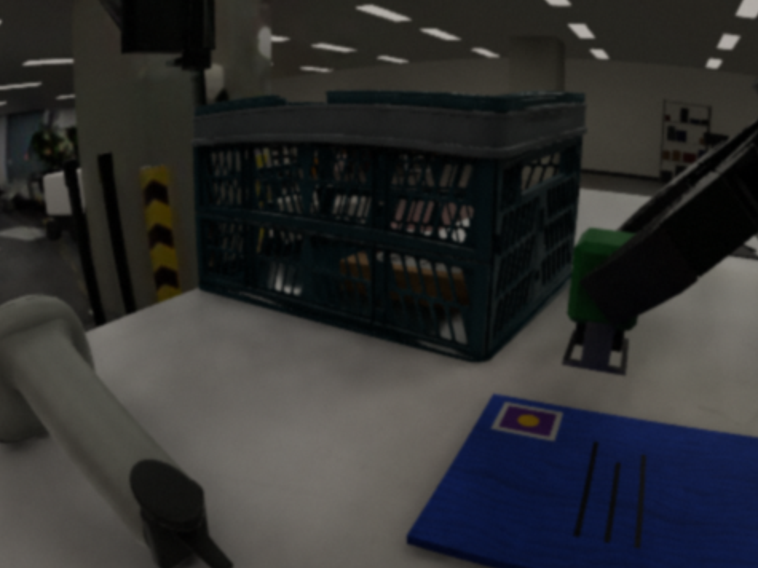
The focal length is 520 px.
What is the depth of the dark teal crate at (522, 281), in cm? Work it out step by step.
True size ≈ 17.0 cm
Edge pixels: (387, 341), (389, 91)
Size in the image = √((389 − 387)² + (341 − 91)²) = 250 px
Depth = focal length × true size ÷ size in the image = 520 × 17.0 ÷ 250 = 35.4 cm
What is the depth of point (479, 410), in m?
0.275
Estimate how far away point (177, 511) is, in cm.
14.3
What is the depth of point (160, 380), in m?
0.299
